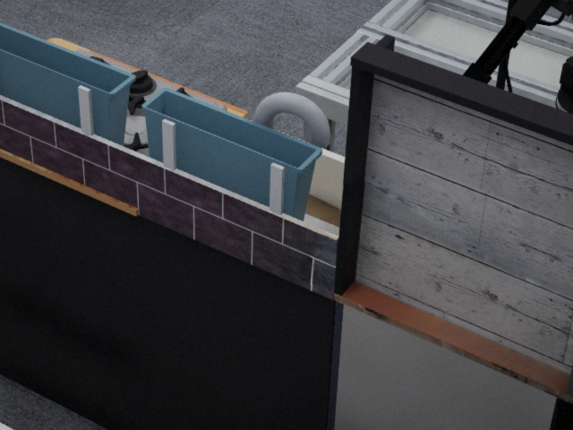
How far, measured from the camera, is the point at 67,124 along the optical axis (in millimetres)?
1986

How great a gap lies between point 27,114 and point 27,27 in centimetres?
137.9

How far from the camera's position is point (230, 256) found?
77.00 inches

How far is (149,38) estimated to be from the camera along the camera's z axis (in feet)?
10.905

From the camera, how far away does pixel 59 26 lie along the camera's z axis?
3.351 metres

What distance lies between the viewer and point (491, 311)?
178.8cm

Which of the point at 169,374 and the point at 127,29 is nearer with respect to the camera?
the point at 169,374

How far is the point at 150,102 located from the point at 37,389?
0.734 meters

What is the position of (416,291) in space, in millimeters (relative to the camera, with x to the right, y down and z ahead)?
(170, 100, 1841)

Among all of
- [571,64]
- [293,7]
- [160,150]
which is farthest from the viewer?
[293,7]

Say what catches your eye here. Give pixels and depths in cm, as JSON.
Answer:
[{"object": "tap spout", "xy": [262, 113], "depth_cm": 185.3}]

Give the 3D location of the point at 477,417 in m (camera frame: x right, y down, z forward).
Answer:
(0.252, 0.267, 1.856)

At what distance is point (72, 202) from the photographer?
2083 mm

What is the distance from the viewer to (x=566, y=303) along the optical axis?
5.615 ft

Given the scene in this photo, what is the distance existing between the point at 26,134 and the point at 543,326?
796mm

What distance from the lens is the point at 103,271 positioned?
2135mm

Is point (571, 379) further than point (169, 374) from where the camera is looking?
No

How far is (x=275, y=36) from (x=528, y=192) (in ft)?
5.805
